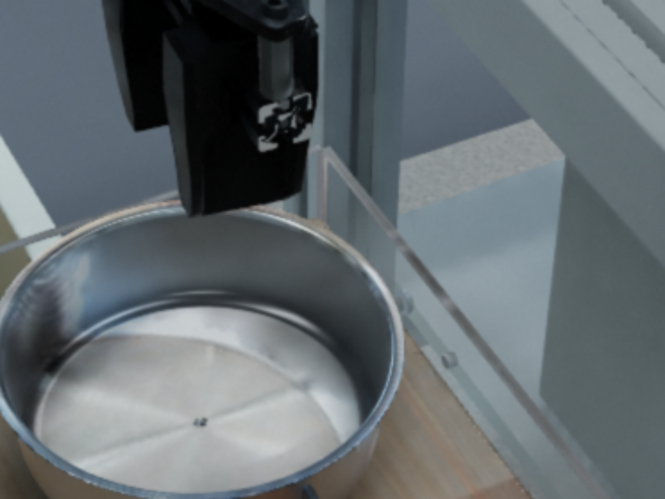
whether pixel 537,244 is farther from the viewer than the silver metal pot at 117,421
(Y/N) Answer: Y
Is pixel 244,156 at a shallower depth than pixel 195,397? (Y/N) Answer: Y
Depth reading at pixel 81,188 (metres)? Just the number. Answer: 1.376
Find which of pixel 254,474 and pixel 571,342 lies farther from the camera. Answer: pixel 571,342
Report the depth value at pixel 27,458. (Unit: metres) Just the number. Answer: 0.522
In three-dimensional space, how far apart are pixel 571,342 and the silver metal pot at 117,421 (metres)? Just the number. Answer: 0.428
